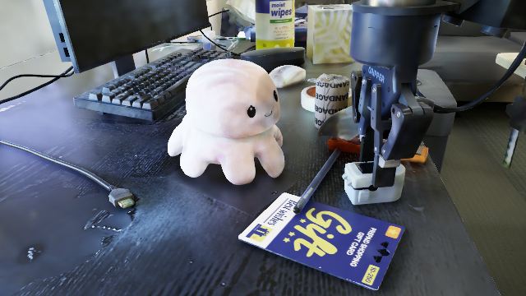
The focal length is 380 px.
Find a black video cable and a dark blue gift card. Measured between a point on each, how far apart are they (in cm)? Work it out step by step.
Black video cable: pixel (126, 200), depth ≈ 41.5 cm
Dark blue gift card: pixel (331, 242), depth ≈ 34.9 cm
Gap in the image plane ≈ 21.4 cm
Depth gap = 41.5 - 34.9 = 6.6 cm
Straight-line distance = √(gap in the image plane² + depth gap²) = √(21.4² + 6.6²) = 22.4 cm
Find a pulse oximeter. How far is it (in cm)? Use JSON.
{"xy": [362, 178], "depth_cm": 38.9}
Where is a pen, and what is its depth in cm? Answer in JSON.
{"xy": [315, 181], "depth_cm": 43.3}
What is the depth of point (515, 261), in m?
1.320
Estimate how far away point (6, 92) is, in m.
0.930
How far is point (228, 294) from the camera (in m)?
0.302
